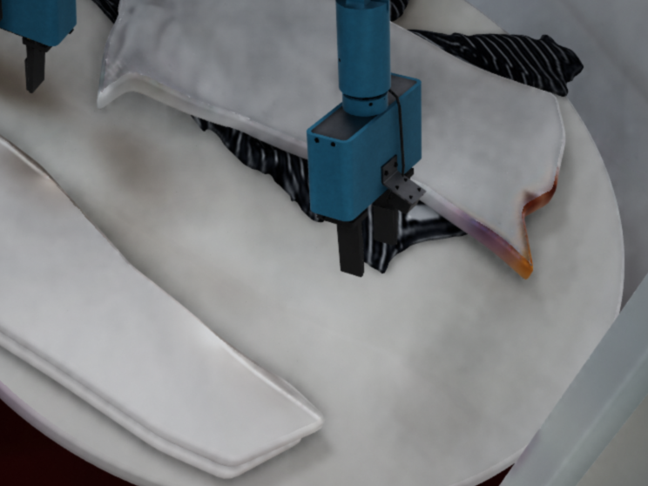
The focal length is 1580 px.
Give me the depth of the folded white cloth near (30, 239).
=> Around 1.56 m.
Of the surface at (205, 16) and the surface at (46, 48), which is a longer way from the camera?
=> The surface at (205, 16).
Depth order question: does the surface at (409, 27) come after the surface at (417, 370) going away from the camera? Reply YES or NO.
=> YES.
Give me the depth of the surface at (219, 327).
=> Around 1.59 m.
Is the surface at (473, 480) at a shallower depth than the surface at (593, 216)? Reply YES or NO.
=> YES.
